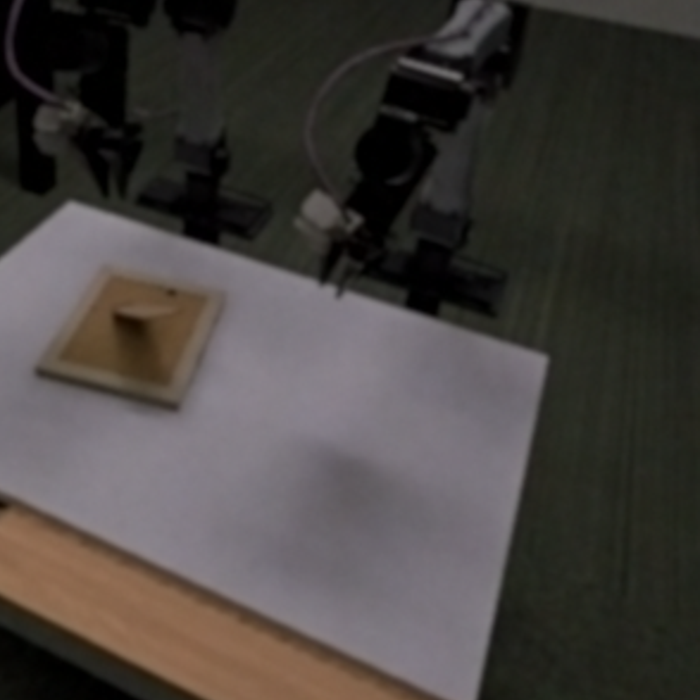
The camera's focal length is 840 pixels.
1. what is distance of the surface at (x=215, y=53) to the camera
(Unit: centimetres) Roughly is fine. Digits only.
119
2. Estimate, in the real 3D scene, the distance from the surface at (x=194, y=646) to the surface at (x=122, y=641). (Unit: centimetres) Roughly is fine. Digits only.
7
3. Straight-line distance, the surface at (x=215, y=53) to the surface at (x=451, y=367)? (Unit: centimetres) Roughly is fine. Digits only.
56
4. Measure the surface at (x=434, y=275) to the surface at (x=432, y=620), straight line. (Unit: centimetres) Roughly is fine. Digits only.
57
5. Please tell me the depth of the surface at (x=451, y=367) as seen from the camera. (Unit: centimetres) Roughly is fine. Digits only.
122
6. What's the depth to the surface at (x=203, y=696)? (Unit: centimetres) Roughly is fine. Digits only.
82
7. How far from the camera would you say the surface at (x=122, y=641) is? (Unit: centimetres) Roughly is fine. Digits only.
84
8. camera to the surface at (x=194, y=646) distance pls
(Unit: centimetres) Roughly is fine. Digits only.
85
